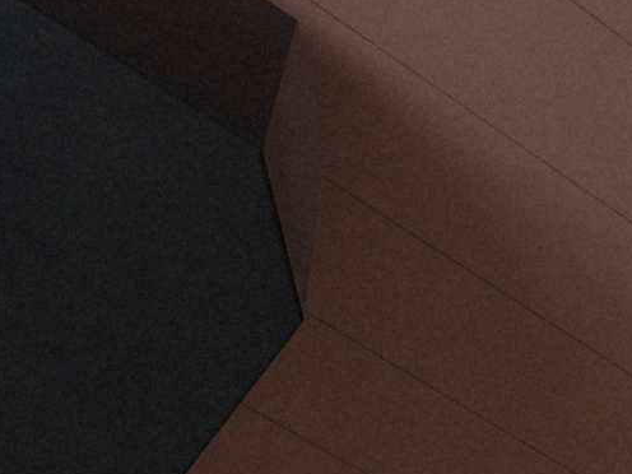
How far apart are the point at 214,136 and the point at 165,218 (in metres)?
0.045

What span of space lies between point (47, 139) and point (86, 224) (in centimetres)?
4.2

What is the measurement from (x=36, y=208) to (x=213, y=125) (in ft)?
0.291

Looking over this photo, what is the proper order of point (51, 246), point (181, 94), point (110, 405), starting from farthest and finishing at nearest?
point (110, 405) → point (51, 246) → point (181, 94)

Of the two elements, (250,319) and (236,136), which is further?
(250,319)

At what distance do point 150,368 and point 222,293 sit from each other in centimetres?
5.5

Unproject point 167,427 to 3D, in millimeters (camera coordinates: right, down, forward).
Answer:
(-72, 92, 525)

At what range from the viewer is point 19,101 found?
45.4cm

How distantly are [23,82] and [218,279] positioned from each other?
0.390 feet

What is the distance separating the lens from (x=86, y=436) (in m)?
0.530

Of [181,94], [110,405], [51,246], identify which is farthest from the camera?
[110,405]

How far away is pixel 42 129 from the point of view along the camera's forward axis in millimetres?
459

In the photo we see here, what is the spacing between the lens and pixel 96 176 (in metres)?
0.468

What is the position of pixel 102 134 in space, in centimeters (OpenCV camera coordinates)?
(-9.0, -4.3, 45.9)

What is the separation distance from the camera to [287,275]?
48.4 cm

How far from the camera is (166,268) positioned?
486 mm

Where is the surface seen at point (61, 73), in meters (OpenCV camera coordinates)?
(-0.104, -0.067, 0.448)

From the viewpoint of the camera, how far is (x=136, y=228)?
1.567ft

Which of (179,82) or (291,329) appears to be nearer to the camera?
(179,82)

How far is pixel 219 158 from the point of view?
46.0 centimetres

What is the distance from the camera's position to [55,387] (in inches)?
20.41

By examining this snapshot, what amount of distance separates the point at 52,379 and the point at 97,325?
38 mm

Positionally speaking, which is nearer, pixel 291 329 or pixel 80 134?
pixel 80 134
